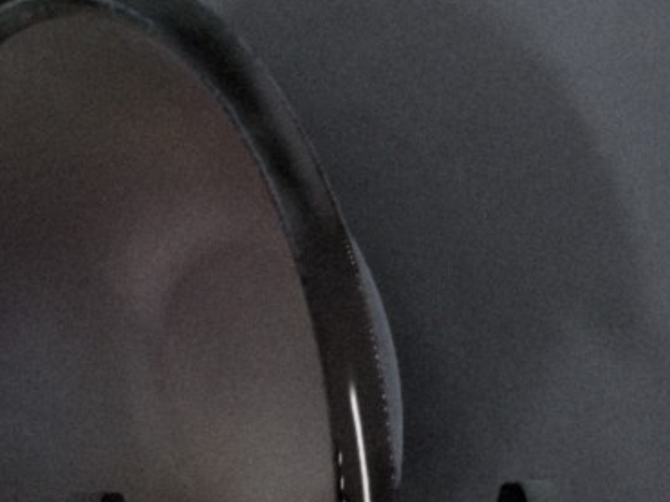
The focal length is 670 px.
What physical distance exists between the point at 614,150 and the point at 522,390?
0.055 m

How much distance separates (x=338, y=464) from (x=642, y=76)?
0.326 ft

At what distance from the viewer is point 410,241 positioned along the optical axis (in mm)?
168

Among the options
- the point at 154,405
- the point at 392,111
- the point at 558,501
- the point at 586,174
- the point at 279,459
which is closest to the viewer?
the point at 558,501

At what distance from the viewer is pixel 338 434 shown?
0.291ft

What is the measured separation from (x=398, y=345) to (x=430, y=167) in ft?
0.149

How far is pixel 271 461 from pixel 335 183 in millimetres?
82

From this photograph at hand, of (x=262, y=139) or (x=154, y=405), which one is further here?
(x=154, y=405)

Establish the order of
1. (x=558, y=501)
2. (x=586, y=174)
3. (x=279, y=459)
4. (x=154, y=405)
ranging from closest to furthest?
(x=558, y=501)
(x=586, y=174)
(x=279, y=459)
(x=154, y=405)

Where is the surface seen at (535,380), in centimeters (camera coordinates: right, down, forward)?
(4.4, 2.8, 15.0)

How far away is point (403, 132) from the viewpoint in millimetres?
169

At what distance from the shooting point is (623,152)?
0.138 metres

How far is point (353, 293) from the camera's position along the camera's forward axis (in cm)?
8.9

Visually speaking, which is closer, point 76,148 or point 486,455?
point 486,455

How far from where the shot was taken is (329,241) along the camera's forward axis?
91 mm

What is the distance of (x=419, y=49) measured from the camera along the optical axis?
0.166 meters

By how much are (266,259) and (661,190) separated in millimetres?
105

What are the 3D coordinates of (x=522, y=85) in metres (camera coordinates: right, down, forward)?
(0.042, -0.037, 0.151)

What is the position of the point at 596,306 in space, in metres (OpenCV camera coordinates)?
(0.054, 0.011, 0.142)

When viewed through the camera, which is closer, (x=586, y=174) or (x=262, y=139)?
(x=262, y=139)

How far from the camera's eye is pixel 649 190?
135 millimetres

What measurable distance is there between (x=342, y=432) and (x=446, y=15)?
0.112 meters

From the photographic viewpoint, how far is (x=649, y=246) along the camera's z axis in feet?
0.444
